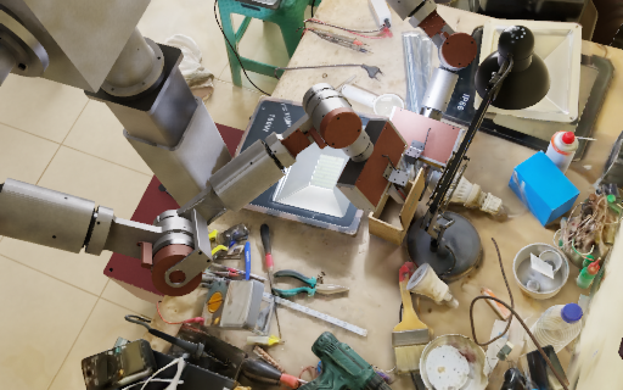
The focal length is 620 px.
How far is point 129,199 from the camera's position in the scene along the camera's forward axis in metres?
2.299

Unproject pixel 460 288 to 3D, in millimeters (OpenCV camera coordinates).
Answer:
(311, 194, 1300)

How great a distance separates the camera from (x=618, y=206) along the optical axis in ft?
4.129

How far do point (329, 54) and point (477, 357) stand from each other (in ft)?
2.699

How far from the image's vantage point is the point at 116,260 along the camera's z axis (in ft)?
6.117

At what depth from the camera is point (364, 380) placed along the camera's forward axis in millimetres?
1183

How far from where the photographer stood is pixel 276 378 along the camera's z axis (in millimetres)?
1256

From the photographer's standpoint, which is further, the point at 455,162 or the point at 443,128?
the point at 443,128

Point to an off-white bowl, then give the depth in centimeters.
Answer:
(476,361), 122.1 centimeters

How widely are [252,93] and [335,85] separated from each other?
0.930m

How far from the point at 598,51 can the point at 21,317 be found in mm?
1975

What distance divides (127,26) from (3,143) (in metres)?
1.731

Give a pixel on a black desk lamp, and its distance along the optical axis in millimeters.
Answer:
(505, 88), 1084 millimeters

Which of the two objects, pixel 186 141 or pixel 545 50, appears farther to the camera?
pixel 545 50

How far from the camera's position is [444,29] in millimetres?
1217

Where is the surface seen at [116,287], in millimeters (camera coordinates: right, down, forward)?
(-678, 319, 2161)

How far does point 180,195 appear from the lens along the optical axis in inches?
62.95

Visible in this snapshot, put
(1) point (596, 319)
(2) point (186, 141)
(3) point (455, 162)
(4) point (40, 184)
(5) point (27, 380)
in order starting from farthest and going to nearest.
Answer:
(4) point (40, 184), (5) point (27, 380), (2) point (186, 141), (1) point (596, 319), (3) point (455, 162)

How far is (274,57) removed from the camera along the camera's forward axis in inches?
97.70
